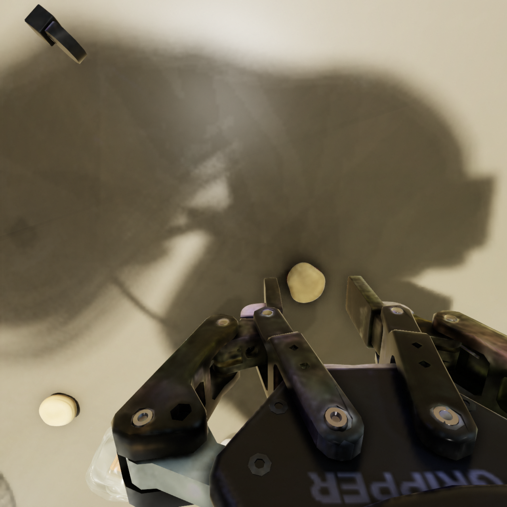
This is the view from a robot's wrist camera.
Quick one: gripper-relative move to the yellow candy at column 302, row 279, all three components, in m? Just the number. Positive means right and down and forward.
[-0.004, -0.005, 0.007]

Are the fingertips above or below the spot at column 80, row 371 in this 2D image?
above

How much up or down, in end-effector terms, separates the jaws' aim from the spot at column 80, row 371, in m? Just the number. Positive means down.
0.073

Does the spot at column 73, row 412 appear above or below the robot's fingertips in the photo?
below

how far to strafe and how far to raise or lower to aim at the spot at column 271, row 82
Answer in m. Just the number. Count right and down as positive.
[-0.024, -0.111]

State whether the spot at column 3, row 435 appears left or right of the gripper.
left

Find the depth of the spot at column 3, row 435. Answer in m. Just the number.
0.234

